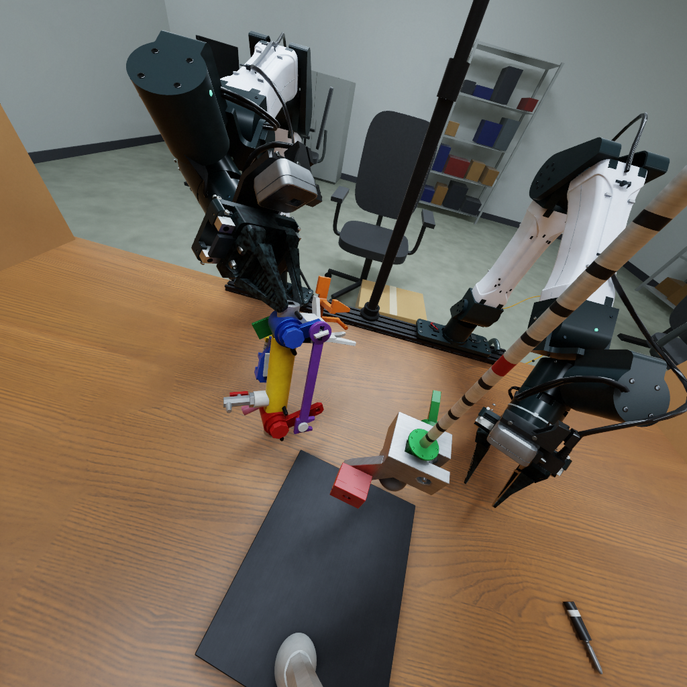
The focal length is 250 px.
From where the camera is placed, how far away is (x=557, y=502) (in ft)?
1.50

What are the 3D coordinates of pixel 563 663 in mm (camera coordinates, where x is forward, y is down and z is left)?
(317, 398, -274)

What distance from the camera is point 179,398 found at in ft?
1.49

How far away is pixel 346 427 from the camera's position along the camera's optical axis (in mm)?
478

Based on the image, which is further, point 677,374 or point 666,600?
point 666,600

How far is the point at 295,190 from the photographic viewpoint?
8.33 inches

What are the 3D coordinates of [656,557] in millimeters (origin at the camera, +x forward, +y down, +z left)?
(424, 358, -522)

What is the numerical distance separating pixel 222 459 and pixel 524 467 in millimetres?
420

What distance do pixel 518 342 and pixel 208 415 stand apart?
477 mm

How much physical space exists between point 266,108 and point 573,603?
763 mm

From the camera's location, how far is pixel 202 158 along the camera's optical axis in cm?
23.8

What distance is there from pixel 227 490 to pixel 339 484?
0.28 meters

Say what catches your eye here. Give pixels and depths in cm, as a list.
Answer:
- black handled rod [577, 618]: 34.0 cm
- blue fitting [293, 332]: 24.6 cm
- clamp [402, 470]: 16.6 cm
- cylinder [273, 363]: 27.8 cm

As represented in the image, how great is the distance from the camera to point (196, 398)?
461mm

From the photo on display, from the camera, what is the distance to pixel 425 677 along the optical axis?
0.29m

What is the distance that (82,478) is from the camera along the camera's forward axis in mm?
351

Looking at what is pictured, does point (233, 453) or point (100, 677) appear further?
point (233, 453)

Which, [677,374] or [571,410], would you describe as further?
[571,410]
